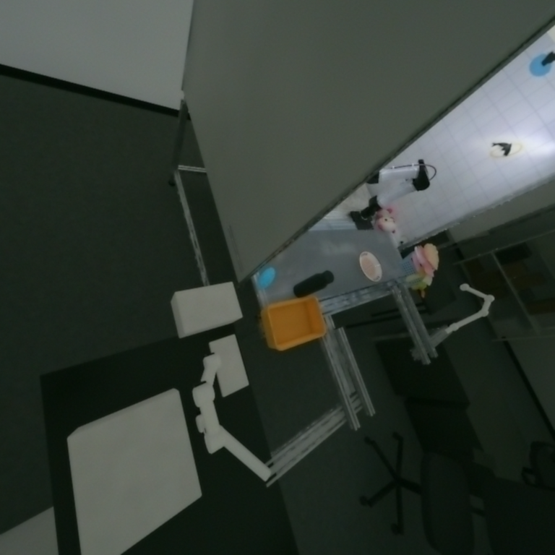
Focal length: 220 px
The span of the orange tub @ 285,333 from edge to edge is six inches.
The orange tub @ 285,333 appears at a camera distance of thirty-four inches.
